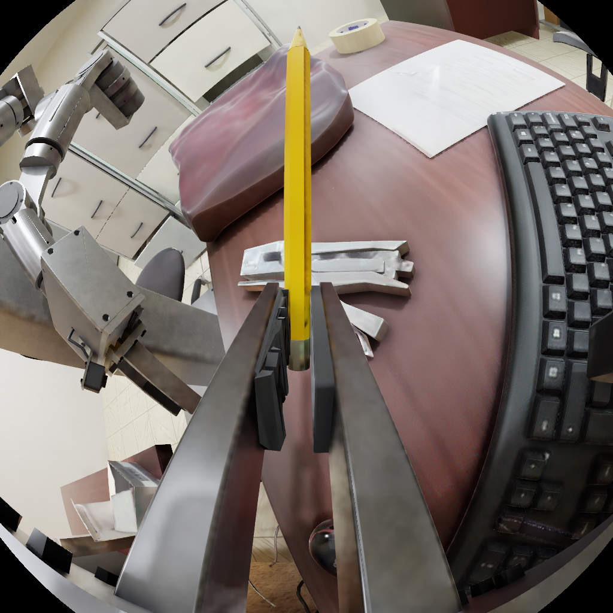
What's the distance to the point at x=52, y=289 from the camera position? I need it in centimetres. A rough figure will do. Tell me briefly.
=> Looks like 14 cm.
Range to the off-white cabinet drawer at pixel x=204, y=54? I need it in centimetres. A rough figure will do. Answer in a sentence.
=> The off-white cabinet drawer at pixel x=204, y=54 sits about 70 cm away.
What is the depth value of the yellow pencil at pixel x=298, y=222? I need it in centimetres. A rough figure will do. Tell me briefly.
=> Around 7 cm.
